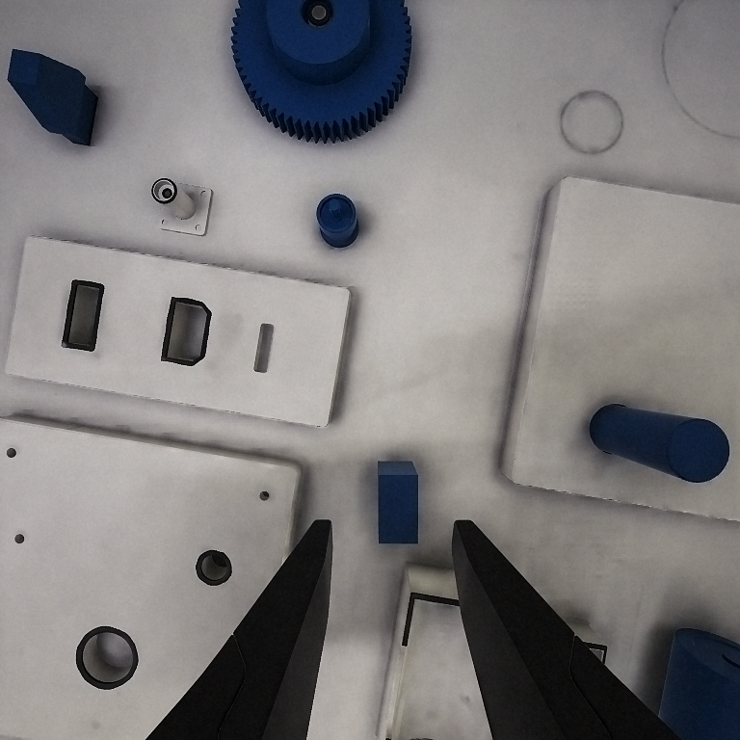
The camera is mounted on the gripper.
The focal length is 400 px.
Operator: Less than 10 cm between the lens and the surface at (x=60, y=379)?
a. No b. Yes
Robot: a
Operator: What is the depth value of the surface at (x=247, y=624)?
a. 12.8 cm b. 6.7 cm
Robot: b
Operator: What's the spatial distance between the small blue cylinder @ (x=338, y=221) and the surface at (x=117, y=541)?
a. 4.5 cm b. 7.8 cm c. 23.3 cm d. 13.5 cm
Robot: d
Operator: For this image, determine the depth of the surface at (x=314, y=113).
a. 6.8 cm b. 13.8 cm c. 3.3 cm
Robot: b
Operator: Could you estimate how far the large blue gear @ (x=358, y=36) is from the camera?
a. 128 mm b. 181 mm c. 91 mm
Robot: a
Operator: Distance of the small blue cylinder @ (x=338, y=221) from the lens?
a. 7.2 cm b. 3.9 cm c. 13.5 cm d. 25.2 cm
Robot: c
